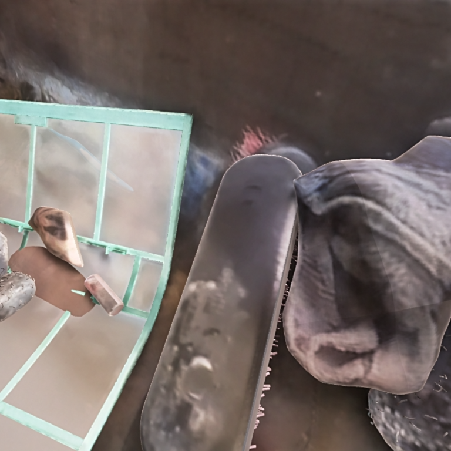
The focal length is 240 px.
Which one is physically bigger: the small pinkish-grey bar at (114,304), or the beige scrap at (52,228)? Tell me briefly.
The beige scrap, by longest dimension.

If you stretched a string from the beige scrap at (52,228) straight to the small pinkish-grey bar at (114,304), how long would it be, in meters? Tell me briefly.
Around 0.091 m.

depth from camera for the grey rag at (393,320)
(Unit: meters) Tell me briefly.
Somewhere near 0.106 m.

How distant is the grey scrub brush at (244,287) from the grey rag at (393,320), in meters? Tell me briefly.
Best guess: 0.069 m.

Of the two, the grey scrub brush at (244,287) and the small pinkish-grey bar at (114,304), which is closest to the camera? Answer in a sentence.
The nearer one is the grey scrub brush.

